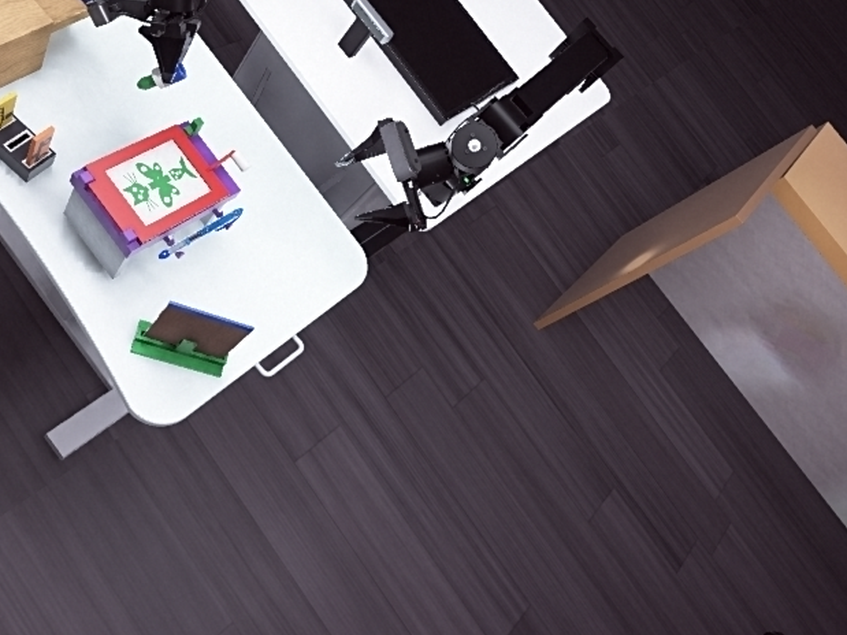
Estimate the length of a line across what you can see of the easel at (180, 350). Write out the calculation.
Actual span ≈ 13.4 cm
Endpoints: (134, 335), (224, 365)
Span in pixels = √((224 - 134)² + (365 - 335)²) = 95 px
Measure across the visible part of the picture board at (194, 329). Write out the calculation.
Actual span ≈ 11.6 cm
Endpoints: (156, 317), (237, 343)
Span in pixels = √((237 - 156)² + (343 - 317)²) = 85 px
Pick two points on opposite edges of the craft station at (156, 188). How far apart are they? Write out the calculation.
Actual span ≈ 22.1 cm
Endpoints: (78, 233), (215, 156)
Span in pixels = √((215 - 78)² + (233 - 156)²) = 157 px
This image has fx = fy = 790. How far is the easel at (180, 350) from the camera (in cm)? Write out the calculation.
Depth = focal length · actual span / span in pixels = 790 · 13.4 / 95 = 111.4 cm
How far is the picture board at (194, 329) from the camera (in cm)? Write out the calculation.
Depth = focal length · actual span / span in pixels = 790 · 11.6 / 85 = 107.8 cm
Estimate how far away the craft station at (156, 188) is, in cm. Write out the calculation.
Depth = focal length · actual span / span in pixels = 790 · 22.1 / 157 = 111.2 cm
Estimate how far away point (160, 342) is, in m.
1.104
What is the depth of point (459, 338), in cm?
223.0
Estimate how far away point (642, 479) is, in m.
2.328
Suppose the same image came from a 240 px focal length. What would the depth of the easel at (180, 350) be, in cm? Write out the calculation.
Depth = focal length · actual span / span in pixels = 240 · 13.4 / 95 = 33.9 cm
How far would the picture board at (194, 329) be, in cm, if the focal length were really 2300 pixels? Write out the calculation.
Depth = focal length · actual span / span in pixels = 2300 · 11.6 / 85 = 313.9 cm
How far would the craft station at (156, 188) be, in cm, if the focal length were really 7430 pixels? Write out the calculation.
Depth = focal length · actual span / span in pixels = 7430 · 22.1 / 157 = 1045.9 cm
